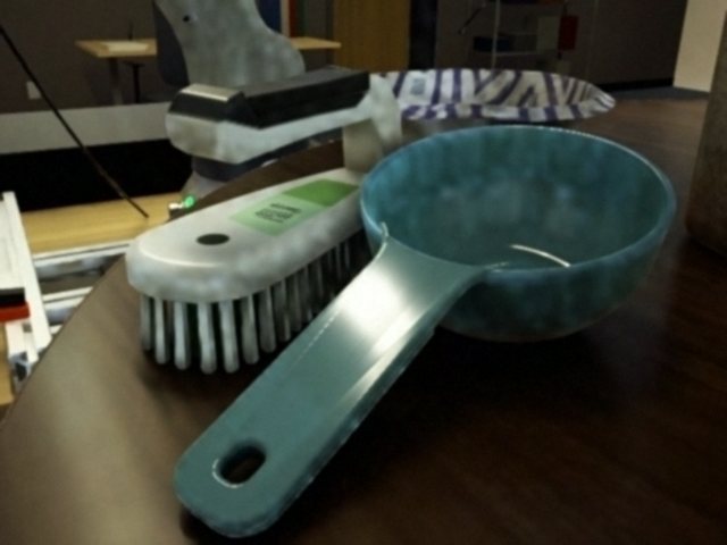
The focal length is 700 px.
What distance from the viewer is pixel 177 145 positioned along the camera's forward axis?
0.167 meters

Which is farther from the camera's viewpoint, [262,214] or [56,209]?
[56,209]

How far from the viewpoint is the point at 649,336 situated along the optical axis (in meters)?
0.191

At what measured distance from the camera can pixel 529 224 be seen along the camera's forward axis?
223 millimetres

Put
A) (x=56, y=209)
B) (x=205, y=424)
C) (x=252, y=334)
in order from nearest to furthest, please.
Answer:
(x=205, y=424) → (x=252, y=334) → (x=56, y=209)

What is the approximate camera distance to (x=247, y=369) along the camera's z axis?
172 mm

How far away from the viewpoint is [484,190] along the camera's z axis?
22.6 centimetres

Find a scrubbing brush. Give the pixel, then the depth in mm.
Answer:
(311,233), 181 mm

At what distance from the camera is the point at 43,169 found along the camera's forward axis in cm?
102.2

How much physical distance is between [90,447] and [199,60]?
0.549 metres

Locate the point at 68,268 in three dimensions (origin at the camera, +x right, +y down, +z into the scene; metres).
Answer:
(-0.329, -0.004, 0.780)

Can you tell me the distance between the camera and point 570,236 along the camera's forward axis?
8.46 inches

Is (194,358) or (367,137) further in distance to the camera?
(367,137)

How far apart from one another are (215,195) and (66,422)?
166 mm

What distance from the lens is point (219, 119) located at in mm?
157

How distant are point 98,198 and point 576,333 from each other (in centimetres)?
100.7

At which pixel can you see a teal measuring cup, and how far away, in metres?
(535,262), 0.214 metres

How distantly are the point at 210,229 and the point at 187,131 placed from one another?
2.8cm

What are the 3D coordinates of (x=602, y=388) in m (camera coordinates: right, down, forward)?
(0.057, 0.028, 0.167)
